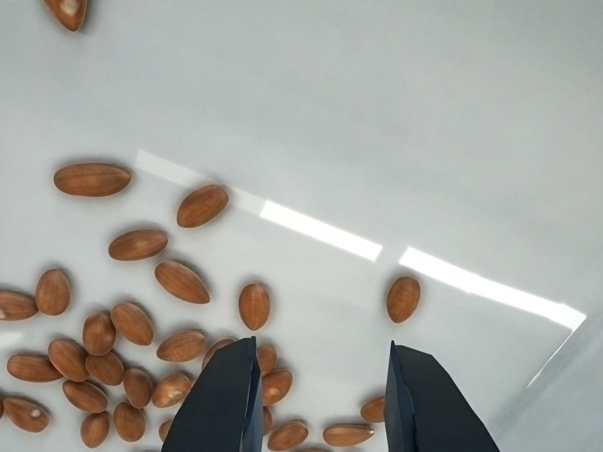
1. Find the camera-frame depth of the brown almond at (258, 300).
17.3 centimetres
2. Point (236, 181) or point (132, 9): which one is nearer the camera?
point (132, 9)
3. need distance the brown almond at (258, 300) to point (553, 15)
12.3 centimetres
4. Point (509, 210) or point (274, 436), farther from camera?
point (274, 436)
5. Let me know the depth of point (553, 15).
13.4 centimetres
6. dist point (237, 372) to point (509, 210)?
10.2 centimetres
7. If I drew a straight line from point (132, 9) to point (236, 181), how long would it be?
5.6 centimetres
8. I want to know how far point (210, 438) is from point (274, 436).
12.0 centimetres
